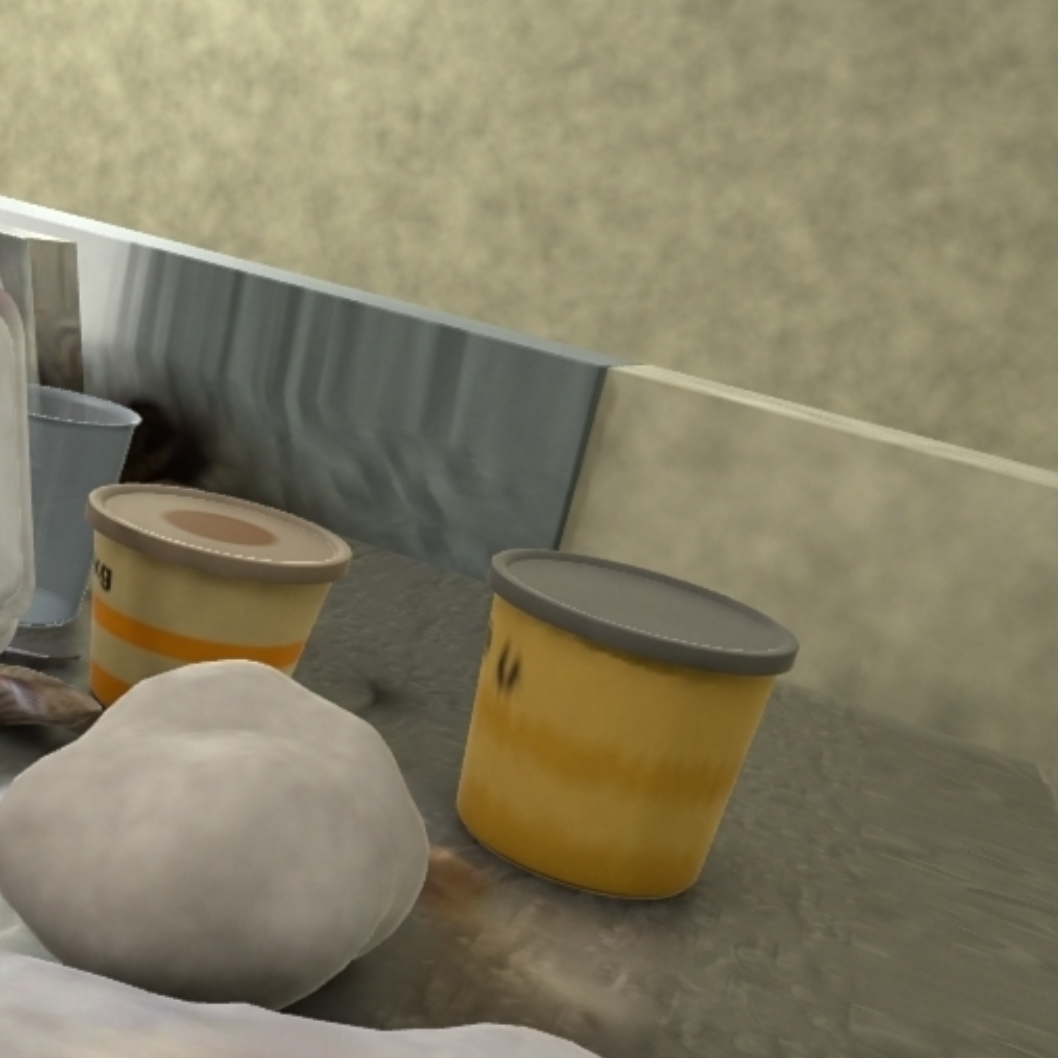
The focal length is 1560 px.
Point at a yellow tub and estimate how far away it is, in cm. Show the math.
Pixel: (637, 760)
Edges: (476, 690), (740, 766)
Size in pixels = sqrt((740 - 476)^2 + (766 - 690)^2) = 275 px
True size ≈ 12.8 cm
Depth = focal length * true size / size in pixels = 1560 * 12.8 / 275 = 72.6 cm
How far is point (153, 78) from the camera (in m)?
2.38
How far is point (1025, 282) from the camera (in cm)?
191.8
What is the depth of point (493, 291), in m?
2.19
